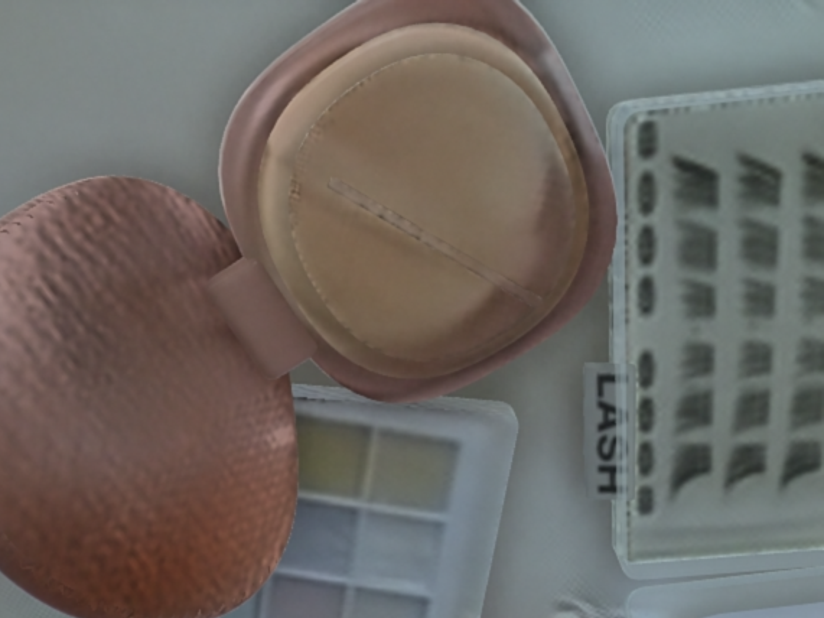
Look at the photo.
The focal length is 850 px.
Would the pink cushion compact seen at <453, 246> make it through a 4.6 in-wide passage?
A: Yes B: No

A

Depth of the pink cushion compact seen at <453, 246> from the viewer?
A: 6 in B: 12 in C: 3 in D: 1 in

A

